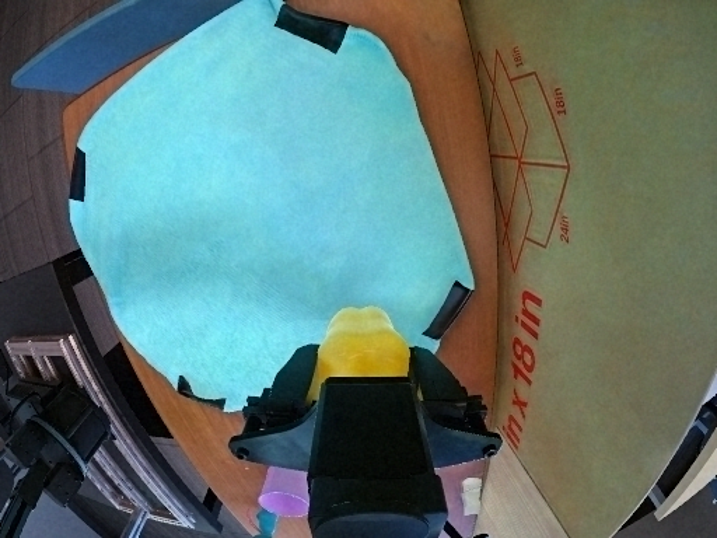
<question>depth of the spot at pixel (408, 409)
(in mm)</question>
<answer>roughly 78 millimetres</answer>
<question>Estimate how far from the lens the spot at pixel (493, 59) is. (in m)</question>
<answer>roughly 0.155 metres</answer>
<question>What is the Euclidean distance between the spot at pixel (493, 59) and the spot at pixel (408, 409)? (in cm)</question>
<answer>roughly 19.5 centimetres</answer>
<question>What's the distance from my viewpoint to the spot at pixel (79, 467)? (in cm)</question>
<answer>roughly 20.7 centimetres</answer>
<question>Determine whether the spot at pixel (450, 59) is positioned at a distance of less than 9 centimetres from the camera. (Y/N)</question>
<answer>N</answer>
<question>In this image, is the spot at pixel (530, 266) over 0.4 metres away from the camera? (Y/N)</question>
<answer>N</answer>
